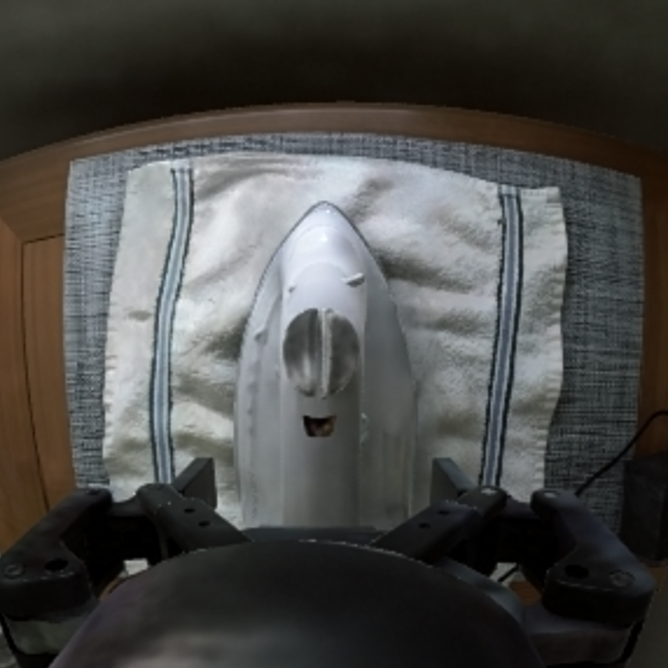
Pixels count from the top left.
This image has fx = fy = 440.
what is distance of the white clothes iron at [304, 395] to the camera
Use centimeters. 15.4 centimetres.
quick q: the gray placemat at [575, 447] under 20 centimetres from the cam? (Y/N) N.
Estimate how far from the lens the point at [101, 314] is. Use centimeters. 28.3 centimetres.
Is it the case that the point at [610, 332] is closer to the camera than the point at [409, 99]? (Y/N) Y.
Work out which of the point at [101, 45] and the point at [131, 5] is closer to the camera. The point at [131, 5].
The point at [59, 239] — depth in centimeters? 28.3 centimetres.
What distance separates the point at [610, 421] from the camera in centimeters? 28.9 centimetres.
